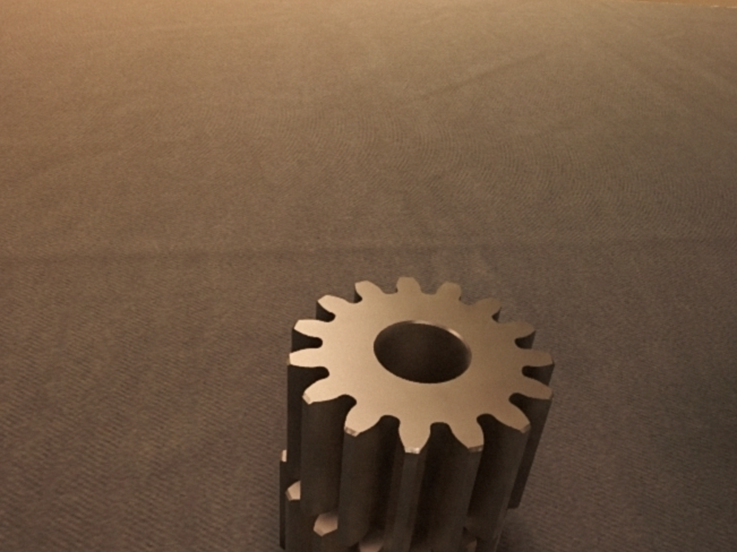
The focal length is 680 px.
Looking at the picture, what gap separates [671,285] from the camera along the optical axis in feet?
0.747

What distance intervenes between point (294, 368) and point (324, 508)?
0.025 m

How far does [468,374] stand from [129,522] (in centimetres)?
7.9

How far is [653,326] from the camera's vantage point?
0.678 feet

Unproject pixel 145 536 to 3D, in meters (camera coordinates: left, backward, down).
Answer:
(0.044, -0.134, 0.051)

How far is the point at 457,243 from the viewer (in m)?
0.240

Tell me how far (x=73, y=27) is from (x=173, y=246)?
26.4 centimetres

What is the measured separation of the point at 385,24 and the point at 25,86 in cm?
25.6

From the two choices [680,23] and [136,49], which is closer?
[136,49]

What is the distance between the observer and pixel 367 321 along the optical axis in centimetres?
11.2

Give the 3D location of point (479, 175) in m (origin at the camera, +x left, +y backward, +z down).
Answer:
(-0.047, -0.291, -0.042)

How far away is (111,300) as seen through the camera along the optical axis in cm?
19.8

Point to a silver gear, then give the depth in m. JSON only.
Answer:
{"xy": [400, 442], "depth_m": 0.091}

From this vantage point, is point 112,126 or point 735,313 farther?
point 112,126

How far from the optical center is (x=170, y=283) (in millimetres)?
207

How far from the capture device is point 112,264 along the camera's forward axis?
0.213m

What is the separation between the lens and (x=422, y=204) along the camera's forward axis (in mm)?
264

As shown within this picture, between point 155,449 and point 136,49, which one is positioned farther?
point 136,49
